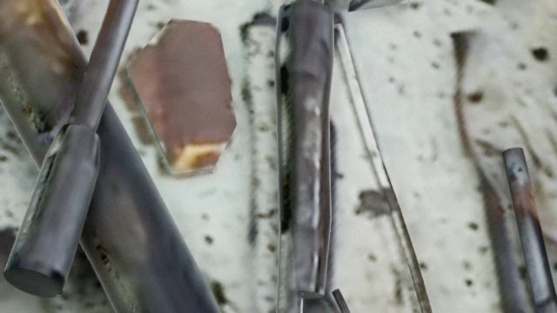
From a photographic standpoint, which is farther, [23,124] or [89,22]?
[89,22]

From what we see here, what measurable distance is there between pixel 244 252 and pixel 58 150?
71 mm

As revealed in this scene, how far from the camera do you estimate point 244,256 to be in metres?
0.500

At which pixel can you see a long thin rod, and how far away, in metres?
[392,205], 0.506 metres

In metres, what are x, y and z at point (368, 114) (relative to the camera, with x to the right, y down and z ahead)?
(0.029, -0.014, 0.520)

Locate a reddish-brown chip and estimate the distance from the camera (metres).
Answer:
(186,128), 0.511 metres

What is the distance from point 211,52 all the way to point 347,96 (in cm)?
4.7

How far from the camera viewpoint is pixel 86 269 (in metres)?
0.496

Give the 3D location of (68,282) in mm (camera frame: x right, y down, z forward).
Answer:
(-65, 39, 494)

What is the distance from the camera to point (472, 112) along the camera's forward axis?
52.2cm

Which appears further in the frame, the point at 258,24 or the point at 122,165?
the point at 258,24

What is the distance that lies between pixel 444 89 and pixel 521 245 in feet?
0.194

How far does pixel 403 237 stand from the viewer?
0.502 m

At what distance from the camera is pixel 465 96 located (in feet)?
1.719

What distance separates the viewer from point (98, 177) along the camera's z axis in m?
0.476

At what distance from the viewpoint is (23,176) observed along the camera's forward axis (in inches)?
19.91

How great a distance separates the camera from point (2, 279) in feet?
1.618

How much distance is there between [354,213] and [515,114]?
0.064 meters
